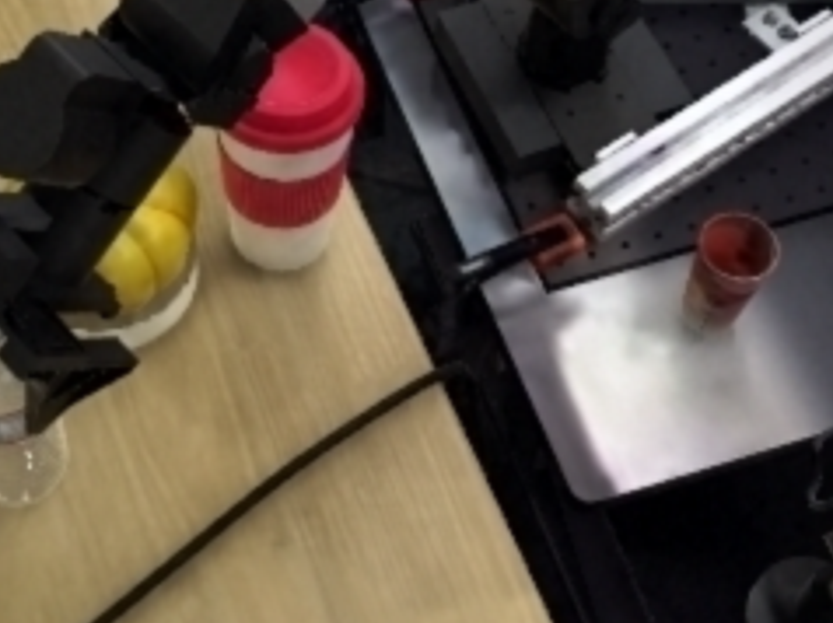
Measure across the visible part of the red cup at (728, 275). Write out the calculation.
True span ≈ 4.6 cm
Edge pixels: (693, 258), (757, 290)
Apparent span = √((757 - 693)² + (290 - 258)²) = 72 px
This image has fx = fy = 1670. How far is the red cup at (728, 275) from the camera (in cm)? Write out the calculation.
Depth = focal length × true span / apparent span = 1670 × 4.6 / 72 = 106.7 cm
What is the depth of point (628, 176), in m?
1.175
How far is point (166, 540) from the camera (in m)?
1.037
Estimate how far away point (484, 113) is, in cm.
121.8
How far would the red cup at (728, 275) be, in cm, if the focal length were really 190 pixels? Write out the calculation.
Depth = focal length × true span / apparent span = 190 × 4.6 / 72 = 12.1 cm
